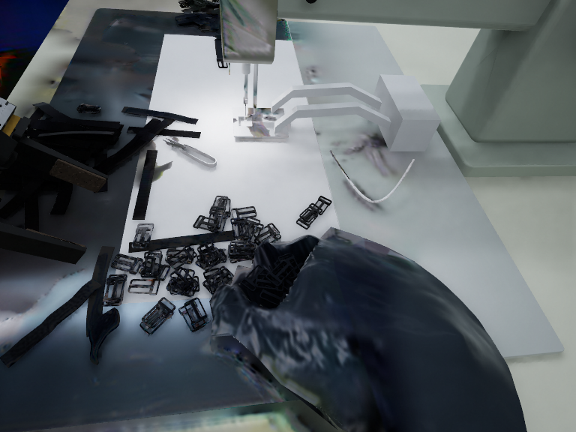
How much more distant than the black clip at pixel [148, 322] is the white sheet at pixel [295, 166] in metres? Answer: 0.192 m
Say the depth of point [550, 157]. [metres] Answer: 0.650 m
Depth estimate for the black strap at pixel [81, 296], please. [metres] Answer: 0.412 m
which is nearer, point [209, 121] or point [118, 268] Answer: point [118, 268]
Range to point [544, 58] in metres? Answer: 0.531 m
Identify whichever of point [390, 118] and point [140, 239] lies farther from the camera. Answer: point [390, 118]
